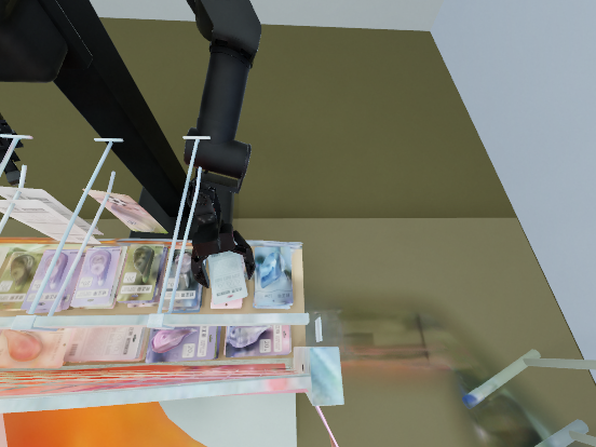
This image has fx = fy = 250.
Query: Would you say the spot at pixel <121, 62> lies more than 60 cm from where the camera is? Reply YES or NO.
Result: YES
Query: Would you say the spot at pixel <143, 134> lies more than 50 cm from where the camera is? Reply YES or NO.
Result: YES
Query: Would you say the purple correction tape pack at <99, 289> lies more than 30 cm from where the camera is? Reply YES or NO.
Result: YES
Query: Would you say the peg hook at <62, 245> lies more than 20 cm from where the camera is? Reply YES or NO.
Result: YES
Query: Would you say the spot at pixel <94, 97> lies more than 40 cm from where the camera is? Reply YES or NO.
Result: YES
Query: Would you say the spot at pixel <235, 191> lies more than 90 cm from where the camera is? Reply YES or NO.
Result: NO
